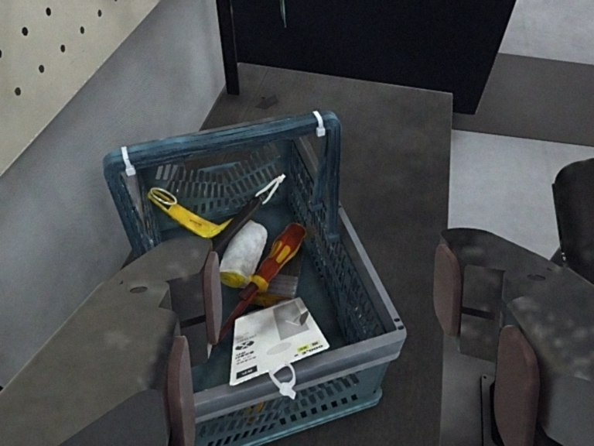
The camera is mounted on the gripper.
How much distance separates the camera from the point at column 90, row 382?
It's about 92 mm away.
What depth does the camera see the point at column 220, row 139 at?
It's about 349 mm away.
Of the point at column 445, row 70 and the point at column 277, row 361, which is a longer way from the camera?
Farther: the point at column 445, row 70
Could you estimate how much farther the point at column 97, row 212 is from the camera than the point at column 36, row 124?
My estimate is 164 mm.
